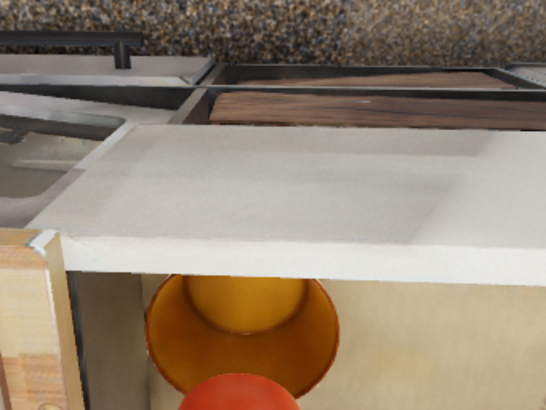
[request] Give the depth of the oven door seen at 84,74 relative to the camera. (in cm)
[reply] That's 47.7 centimeters.
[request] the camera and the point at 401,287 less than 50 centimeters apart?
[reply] yep
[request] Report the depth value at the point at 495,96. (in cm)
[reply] About 47.1 centimeters from the camera.
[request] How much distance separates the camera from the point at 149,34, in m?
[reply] Roughly 0.628 meters.
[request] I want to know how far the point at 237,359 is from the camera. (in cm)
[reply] About 25.2 centimeters.
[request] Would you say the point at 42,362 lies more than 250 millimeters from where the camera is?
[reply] nope
